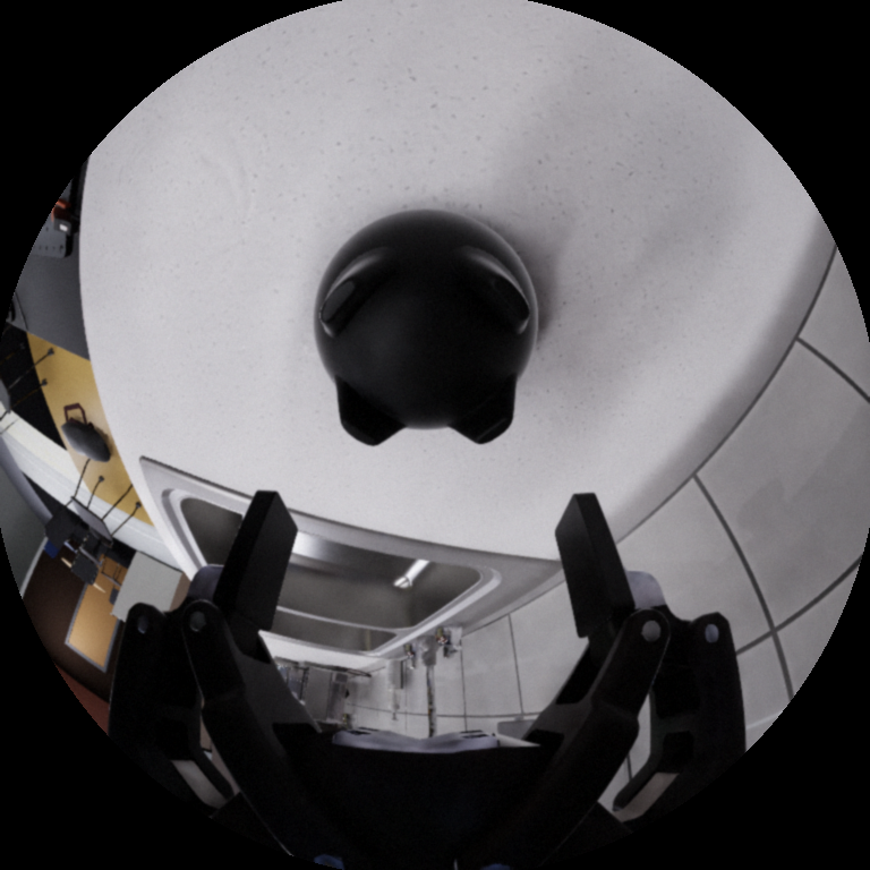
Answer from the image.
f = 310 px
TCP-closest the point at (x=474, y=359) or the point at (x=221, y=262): the point at (x=474, y=359)
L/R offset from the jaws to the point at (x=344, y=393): left: 36 mm
